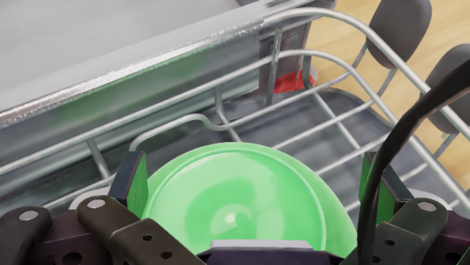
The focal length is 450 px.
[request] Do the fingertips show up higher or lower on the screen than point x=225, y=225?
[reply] In the camera image, the fingertips appear higher than point x=225, y=225.
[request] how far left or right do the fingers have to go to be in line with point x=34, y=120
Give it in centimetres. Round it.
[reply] 12 centimetres to the left to line up with point x=34, y=120.
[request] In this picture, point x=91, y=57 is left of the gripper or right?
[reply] left
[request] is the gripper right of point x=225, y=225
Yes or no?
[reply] Yes.
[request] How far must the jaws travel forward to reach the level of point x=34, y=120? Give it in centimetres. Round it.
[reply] Estimated 7 centimetres.
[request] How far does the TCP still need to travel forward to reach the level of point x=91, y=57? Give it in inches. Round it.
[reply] Estimated 10 inches.
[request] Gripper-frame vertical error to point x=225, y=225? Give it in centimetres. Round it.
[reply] For the arm to point straight at point x=225, y=225, its up/down shift in the tool frame is 4 centimetres down.
